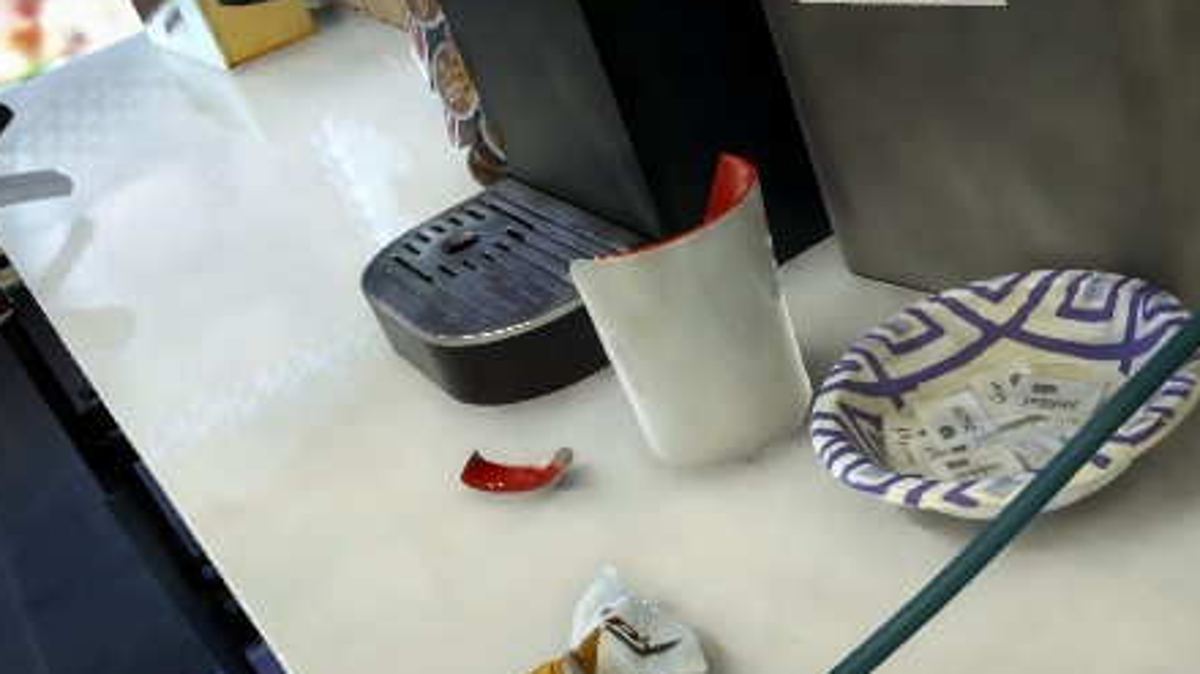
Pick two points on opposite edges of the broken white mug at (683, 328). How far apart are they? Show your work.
True span ≈ 7.7 cm
Opposite edges: (611, 362), (779, 285)
Span in the image = √((779 - 611)² + (362 - 285)²) = 185 px
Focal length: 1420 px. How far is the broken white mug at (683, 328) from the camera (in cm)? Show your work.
Distance from the camera = focal length · true span / span in the image = 1420 · 7.7 / 185 = 59.1 cm
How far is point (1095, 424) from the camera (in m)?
0.384
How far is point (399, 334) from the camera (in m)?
0.755
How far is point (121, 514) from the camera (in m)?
1.234
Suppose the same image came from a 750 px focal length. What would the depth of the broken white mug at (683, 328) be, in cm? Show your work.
Distance from the camera = focal length · true span / span in the image = 750 · 7.7 / 185 = 31.2 cm
